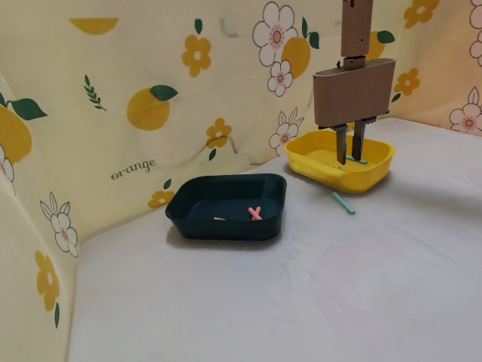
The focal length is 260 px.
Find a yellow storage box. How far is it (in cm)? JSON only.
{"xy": [303, 153], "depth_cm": 75.8}
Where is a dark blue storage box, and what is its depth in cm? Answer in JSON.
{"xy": [268, 190], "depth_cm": 60.8}
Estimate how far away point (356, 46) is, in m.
0.445
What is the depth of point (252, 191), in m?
0.620
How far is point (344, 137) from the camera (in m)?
0.537
